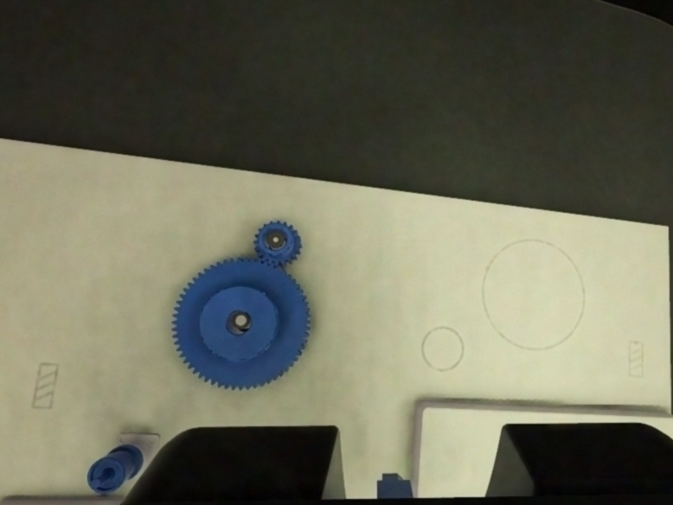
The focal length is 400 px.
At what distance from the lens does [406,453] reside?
0.637ft

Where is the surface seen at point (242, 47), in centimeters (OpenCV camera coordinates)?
(-4.9, -11.2, 23.4)

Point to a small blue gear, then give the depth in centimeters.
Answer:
(263, 235), 19.0 centimeters

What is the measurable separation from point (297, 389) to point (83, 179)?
14.5 cm

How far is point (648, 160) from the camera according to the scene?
0.233 metres

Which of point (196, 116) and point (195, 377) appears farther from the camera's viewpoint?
point (196, 116)

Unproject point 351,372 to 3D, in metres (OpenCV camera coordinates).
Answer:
(0.009, 0.062, 0.200)

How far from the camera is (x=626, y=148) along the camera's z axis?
0.766 feet

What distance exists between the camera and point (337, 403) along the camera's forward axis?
198mm

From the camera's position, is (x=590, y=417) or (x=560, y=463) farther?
(x=590, y=417)

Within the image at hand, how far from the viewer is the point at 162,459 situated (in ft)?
0.144

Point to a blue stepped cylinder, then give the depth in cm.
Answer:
[110,470], 16.7 cm

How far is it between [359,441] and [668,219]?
0.233 metres

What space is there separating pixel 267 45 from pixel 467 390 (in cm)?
21.9

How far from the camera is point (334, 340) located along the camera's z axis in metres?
0.203

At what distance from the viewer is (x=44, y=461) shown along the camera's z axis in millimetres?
191

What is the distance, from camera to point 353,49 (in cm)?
23.7

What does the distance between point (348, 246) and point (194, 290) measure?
77 millimetres

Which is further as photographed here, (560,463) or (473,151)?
(473,151)
